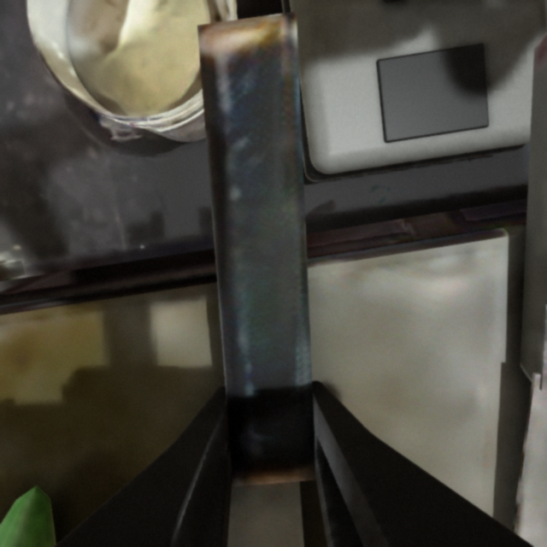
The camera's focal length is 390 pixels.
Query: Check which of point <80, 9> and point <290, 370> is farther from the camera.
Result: point <80, 9>
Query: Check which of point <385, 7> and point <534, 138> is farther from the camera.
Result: point <385, 7>
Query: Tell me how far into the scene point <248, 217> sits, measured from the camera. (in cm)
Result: 8.9
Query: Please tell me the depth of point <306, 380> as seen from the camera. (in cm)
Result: 9.8
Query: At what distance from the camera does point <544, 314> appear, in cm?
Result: 10.8
